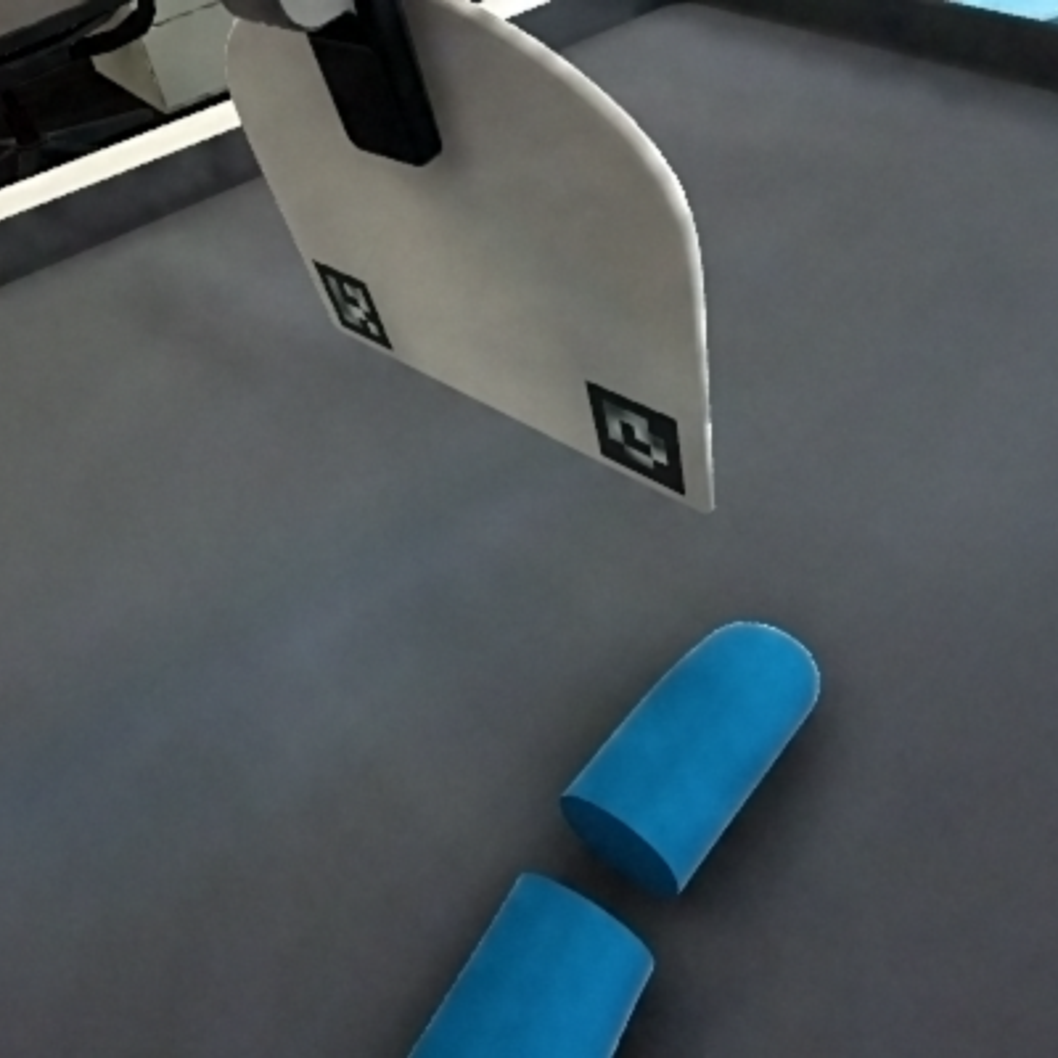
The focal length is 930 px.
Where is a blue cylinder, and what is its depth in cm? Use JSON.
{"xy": [662, 794], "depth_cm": 17.2}
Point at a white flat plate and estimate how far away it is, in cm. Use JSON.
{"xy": [583, 326], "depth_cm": 16.3}
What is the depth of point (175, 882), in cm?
19.9
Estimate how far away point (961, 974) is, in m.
0.17
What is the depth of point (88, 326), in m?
0.36
